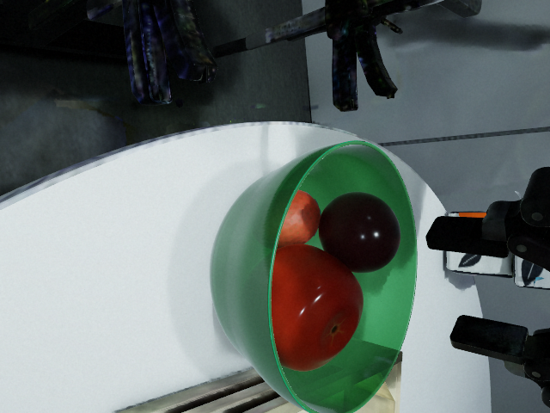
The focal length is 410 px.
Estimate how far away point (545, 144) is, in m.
1.035
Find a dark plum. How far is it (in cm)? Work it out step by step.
Position in the image: (376, 226)
Edges: (327, 205), (394, 256)
Apparent size = √((394 - 327)² + (256 - 205)²) = 84 px
True size ≈ 5.3 cm
Distance from the camera = focal length · true size / apparent size = 410 · 5.3 / 84 = 25.9 cm
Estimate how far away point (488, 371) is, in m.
0.712
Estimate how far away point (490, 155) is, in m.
1.124
